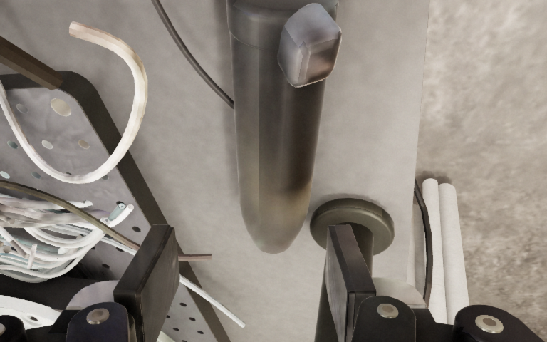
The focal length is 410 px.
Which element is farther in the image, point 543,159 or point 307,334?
point 543,159

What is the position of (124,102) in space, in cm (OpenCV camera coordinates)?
(-8.3, -3.8, 22.7)

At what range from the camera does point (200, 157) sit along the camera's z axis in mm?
245

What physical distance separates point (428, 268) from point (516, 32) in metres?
0.981

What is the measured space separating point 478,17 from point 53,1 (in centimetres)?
106.1

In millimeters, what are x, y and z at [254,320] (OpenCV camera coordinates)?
(-18, 139, 381)

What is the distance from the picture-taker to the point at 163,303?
0.118 m

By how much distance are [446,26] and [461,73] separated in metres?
0.146

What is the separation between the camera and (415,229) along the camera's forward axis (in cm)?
135.7

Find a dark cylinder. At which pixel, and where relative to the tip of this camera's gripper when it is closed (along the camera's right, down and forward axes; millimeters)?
[288,68], offset (11, -59, -4)

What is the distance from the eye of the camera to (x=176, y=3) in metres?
0.180

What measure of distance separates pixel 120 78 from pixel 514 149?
1303mm

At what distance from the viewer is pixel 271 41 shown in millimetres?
139

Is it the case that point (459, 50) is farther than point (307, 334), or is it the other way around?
point (459, 50)

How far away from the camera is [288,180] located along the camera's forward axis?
0.189 m

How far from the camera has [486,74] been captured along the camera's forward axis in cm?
110.2

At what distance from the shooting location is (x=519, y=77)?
3.568ft

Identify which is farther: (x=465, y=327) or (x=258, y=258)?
(x=258, y=258)
